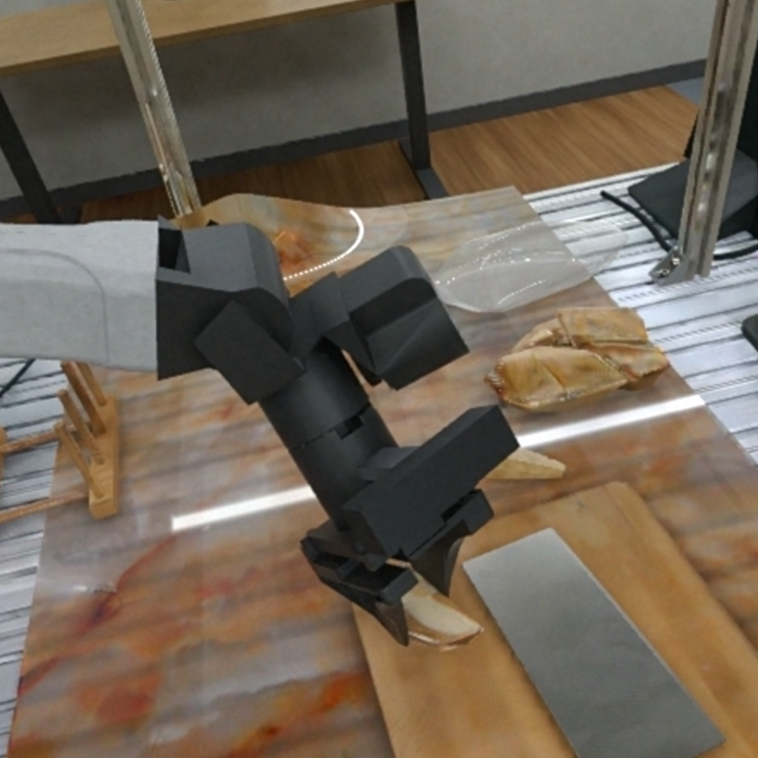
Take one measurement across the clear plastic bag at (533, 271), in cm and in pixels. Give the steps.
True size: about 8.5 cm
Edge pixels: (521, 226), (541, 298)
Size in the image = sqrt((541 - 521)^2 + (298 - 226)^2) = 75 px
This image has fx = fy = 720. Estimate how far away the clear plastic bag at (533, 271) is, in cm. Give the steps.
Distance = focal length * true size / size in the image = 720 * 8.5 / 75 = 81.6 cm
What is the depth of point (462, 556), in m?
0.547
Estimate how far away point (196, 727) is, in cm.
48.8
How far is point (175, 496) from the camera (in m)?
0.653
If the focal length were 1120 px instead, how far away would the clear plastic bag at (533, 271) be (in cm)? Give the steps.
Distance = focal length * true size / size in the image = 1120 * 8.5 / 75 = 126.9 cm
